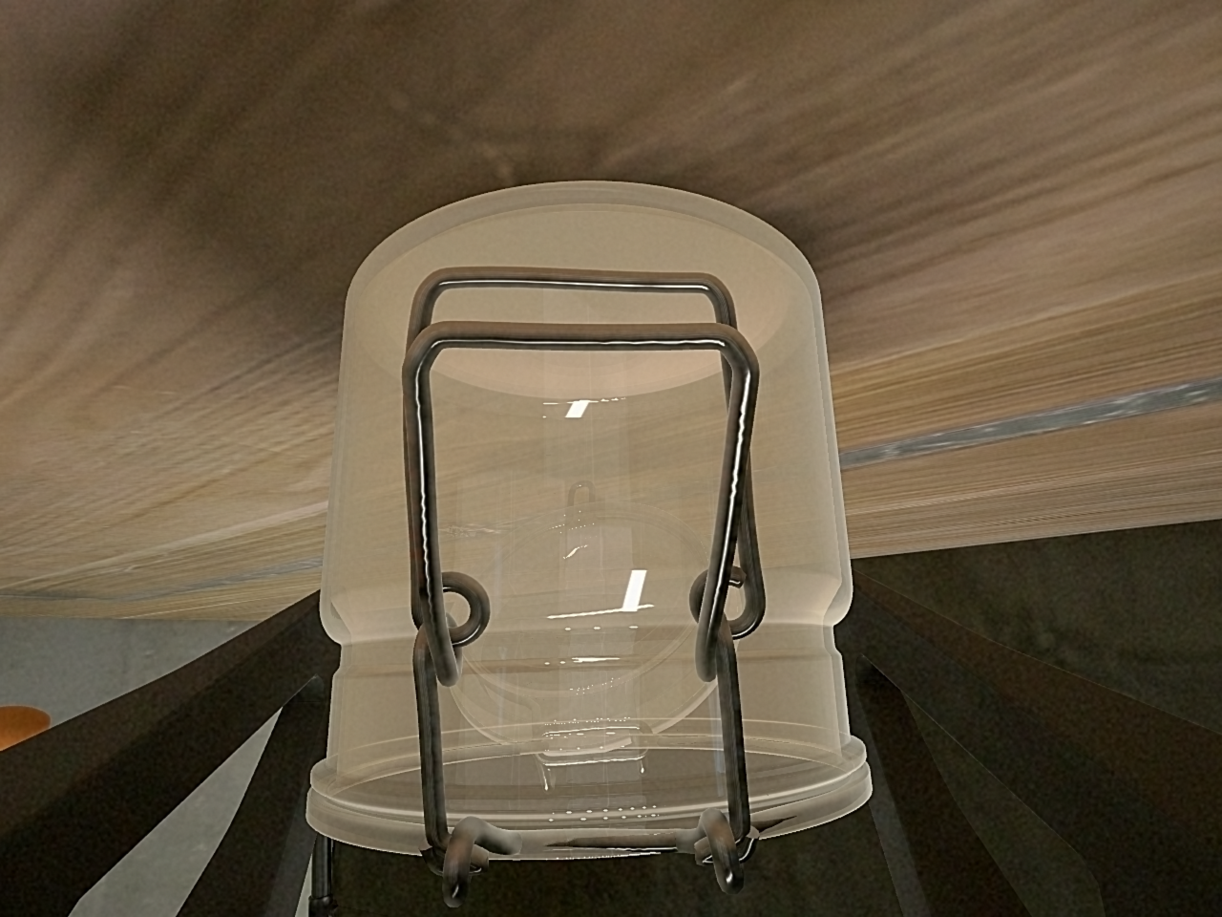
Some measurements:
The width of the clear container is 2.6 inches.
